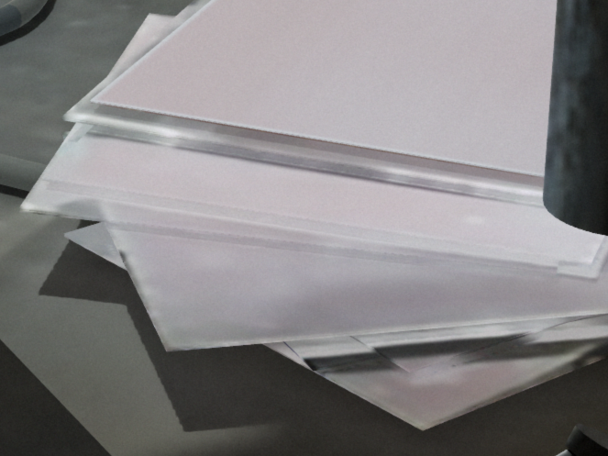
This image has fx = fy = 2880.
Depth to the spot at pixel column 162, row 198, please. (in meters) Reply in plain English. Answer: Somewhere near 0.642 m.
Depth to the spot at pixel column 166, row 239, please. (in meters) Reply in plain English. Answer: Somewhere near 0.632 m.
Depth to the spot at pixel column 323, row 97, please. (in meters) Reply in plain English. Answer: Somewhere near 0.685 m.
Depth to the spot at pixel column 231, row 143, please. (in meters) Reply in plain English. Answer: Somewhere near 0.664 m.
